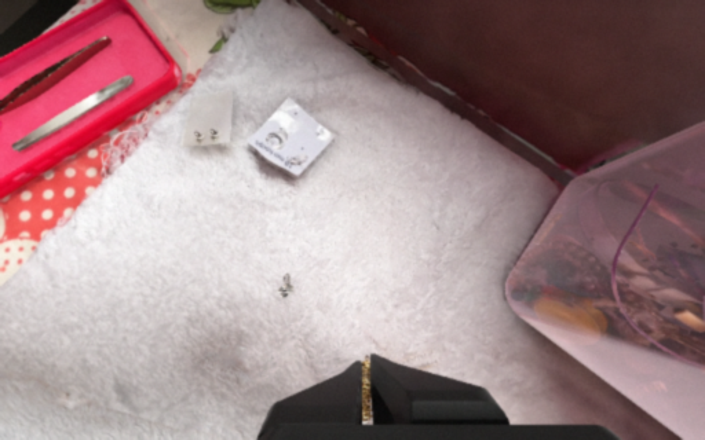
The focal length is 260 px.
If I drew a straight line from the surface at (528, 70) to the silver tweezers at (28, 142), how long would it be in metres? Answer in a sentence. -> The direct distance between the surface at (528, 70) and the silver tweezers at (28, 142) works out to 0.318 metres.
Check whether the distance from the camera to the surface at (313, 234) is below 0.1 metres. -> no
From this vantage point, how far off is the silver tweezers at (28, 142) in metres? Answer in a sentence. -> From the lens, the silver tweezers at (28, 142) are about 0.165 metres away.
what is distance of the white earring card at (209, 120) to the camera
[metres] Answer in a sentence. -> The distance between the camera and the white earring card at (209, 120) comes out to 0.165 metres.
